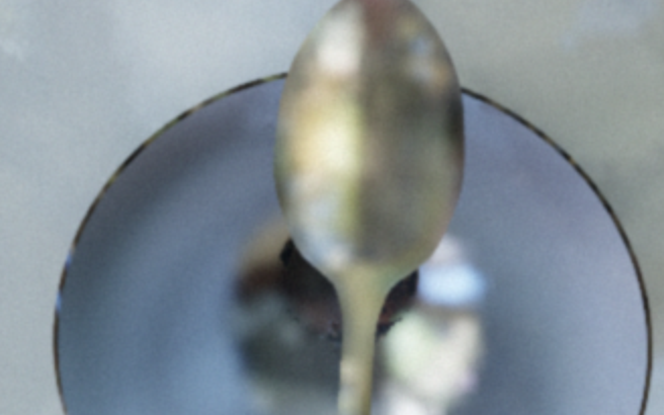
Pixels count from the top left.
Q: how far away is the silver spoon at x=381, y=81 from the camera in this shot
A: ~136mm
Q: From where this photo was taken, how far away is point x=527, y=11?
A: ~200mm
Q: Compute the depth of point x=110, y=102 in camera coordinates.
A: ~206mm
